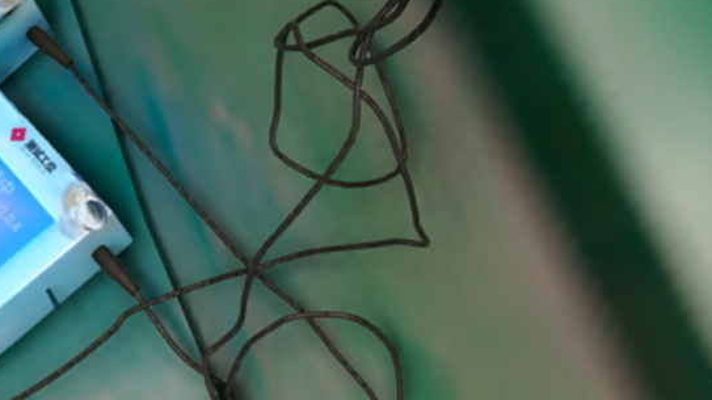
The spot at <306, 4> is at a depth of 61 cm.
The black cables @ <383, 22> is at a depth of 41 cm.
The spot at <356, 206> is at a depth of 57 cm.
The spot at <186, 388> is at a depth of 53 cm.
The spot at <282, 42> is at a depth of 47 cm.
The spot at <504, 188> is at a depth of 57 cm.
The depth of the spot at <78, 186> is 51 cm.
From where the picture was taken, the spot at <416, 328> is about 55 cm away.
